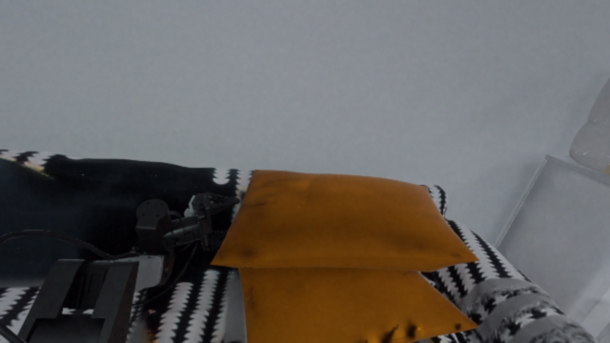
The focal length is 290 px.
<question>I'd like the distance from the camera to point <88, 270>. Reply in plain English.</question>
<answer>From the lens, point <88, 270> is about 0.384 m away.</answer>
<question>How far away does point <91, 293> sit from the point where this was shot? Reply in plain English.</question>
<answer>Looking through the camera, point <91, 293> is about 0.378 m away.</answer>
<question>I want to know how far the orange pillow @ <336, 215> is from the camera. Reply in plain English.</question>
<answer>Relative to the camera, the orange pillow @ <336, 215> sits at a depth of 0.612 m.</answer>
<question>For this image, determine the depth of point <289, 304>. Reply in plain English.</question>
<answer>The range from the camera to point <289, 304> is 0.645 m.</answer>
<question>camera to point <418, 320> longer than camera to point <78, 321>? Write 1 for yes and 0 for no.</question>
<answer>1</answer>
<question>How much distance lies between the orange pillow @ <336, 215> and point <91, 293>, point to point? Reply in plain English.</question>
<answer>Between the orange pillow @ <336, 215> and point <91, 293>, the distance is 0.422 m.</answer>
